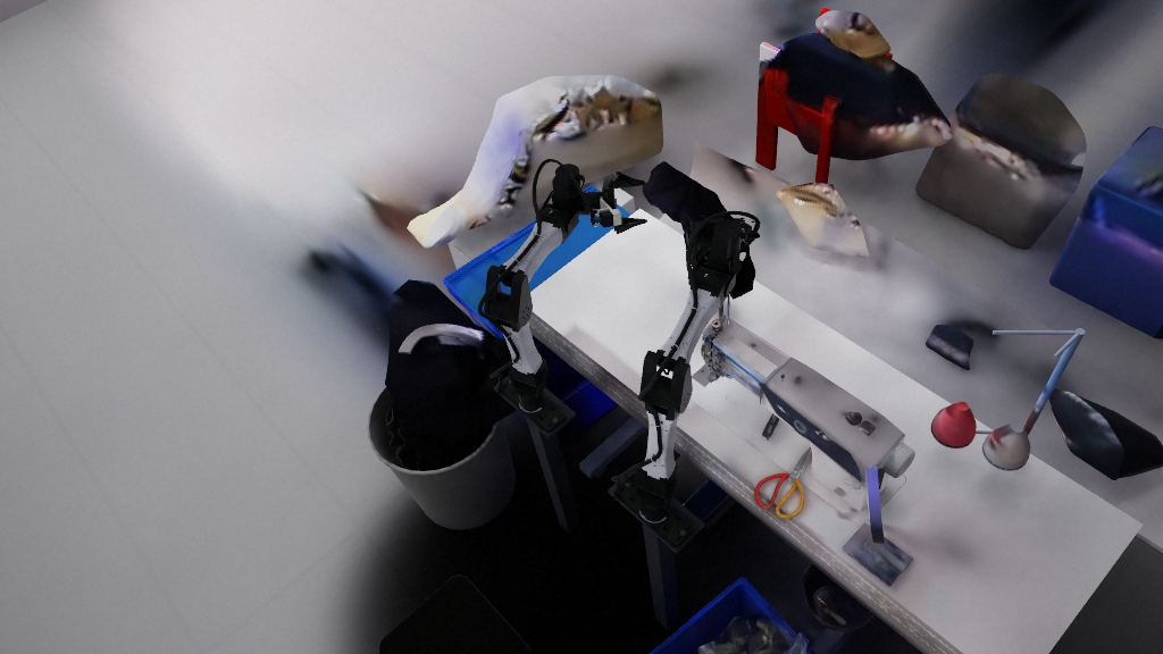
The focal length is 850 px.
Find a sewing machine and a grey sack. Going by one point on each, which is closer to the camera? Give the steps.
Sewing machine: at (852, 446), depth ~ 176.9 cm
Grey sack: at (1000, 168), depth ~ 315.7 cm
Depths: 176.9 < 315.7
Answer: sewing machine
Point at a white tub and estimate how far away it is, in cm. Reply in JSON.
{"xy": [457, 508], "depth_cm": 267.7}
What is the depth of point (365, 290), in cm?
357.1
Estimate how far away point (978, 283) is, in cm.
320.5
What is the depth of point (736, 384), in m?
2.17
